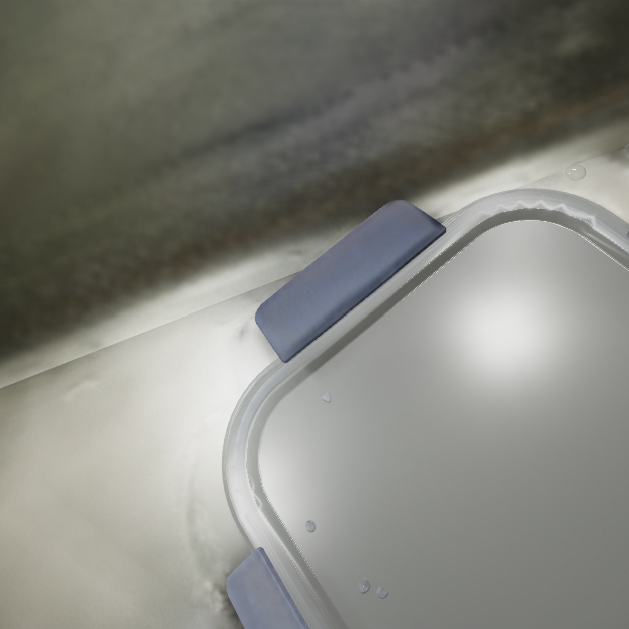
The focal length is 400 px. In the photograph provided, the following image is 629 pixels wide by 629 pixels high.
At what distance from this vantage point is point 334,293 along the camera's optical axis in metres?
0.151

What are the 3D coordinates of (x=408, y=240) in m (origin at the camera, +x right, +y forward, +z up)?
(0.035, 0.152, 0.028)

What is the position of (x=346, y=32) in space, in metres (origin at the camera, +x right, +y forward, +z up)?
(0.009, 0.121, 0.085)

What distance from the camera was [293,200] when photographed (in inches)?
6.62

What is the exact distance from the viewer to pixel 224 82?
4.89 inches

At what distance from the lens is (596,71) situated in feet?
0.509

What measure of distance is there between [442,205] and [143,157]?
0.378 ft

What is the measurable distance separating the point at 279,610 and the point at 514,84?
0.655 ft

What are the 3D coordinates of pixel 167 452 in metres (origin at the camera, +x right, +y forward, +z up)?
(-0.059, 0.160, -0.055)

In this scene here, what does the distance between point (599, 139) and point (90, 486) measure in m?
0.246

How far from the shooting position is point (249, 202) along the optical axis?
0.167 m

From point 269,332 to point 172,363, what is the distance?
49 millimetres

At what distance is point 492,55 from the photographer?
145mm

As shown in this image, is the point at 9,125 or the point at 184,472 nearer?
the point at 9,125

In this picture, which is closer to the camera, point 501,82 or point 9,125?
point 9,125

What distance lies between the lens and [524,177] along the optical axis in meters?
0.161

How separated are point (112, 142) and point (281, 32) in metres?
0.064

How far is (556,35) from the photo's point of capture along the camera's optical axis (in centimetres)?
14.5

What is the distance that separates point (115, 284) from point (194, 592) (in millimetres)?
126

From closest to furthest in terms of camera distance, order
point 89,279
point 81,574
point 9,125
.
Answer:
point 9,125 → point 81,574 → point 89,279

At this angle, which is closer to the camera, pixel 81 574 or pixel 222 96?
pixel 222 96

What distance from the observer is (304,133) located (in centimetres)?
15.2

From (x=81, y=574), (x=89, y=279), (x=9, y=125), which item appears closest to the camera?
(x=9, y=125)
